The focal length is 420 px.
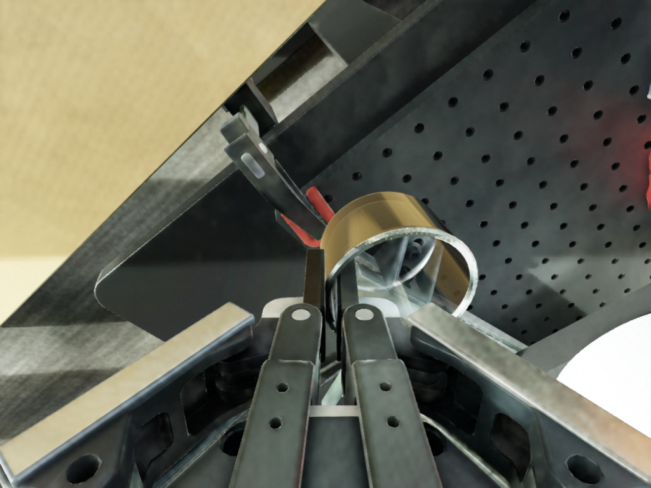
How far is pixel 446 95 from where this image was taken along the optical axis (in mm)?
257

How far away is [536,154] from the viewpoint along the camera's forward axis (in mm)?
293

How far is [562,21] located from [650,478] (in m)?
0.25

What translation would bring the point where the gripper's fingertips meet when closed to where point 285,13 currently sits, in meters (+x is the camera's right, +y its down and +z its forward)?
(-0.025, -0.143, 0.077)

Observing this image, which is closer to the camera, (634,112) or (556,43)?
(556,43)

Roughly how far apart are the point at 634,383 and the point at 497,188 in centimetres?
17.7

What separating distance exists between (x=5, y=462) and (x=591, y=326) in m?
0.40

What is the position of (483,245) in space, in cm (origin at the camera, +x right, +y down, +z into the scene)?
(12.6, 0.1, 33.6)

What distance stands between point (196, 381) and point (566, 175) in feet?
0.99

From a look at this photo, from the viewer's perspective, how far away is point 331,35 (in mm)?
620

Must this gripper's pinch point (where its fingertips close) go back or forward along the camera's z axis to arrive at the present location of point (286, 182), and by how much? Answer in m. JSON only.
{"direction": "forward", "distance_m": 0.100}

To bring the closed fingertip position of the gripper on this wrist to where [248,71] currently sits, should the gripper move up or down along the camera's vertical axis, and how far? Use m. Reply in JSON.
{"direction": "up", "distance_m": 0.115}

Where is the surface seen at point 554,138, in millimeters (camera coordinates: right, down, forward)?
(157, -72, 288)

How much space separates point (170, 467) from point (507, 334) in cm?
36.9

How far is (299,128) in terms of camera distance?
0.876 ft

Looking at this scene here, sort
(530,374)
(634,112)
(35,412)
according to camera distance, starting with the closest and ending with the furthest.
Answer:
(530,374)
(634,112)
(35,412)

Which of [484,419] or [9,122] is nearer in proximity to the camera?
[484,419]

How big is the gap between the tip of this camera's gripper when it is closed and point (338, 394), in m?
0.27

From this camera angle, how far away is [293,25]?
245 mm

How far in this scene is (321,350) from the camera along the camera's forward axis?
5.19 inches

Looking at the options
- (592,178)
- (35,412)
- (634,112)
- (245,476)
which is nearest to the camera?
(245,476)

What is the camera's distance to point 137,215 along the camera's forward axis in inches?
44.17

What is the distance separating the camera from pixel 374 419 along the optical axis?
0.08m

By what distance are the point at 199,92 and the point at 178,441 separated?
213 millimetres

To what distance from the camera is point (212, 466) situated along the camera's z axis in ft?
0.26

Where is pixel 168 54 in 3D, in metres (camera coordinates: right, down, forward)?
(-0.091, -0.110, 0.243)

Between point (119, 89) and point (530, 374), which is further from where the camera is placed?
point (119, 89)
